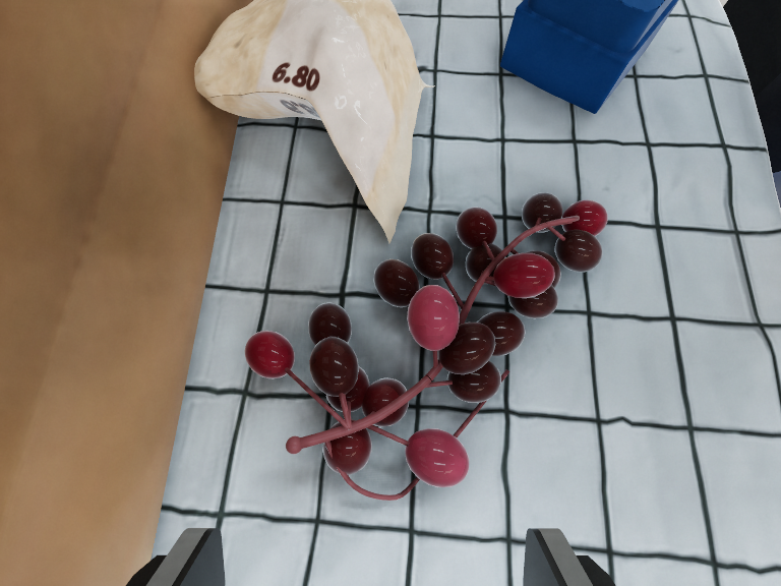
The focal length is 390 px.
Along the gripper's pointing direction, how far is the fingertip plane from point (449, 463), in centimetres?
3.8 cm.
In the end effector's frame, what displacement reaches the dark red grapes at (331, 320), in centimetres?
Left by 2.0 cm; up by 4.2 cm; forward by 6.8 cm.
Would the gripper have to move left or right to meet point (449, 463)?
Right.
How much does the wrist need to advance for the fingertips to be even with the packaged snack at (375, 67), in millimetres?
107 mm.
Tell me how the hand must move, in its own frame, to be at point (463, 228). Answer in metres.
Right by 0.037 m; up by 0.079 m; forward by 0.092 m.
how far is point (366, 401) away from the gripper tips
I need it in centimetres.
5.7 cm.
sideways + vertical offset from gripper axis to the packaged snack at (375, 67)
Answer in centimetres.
Left by 0.3 cm; up by 15.1 cm.
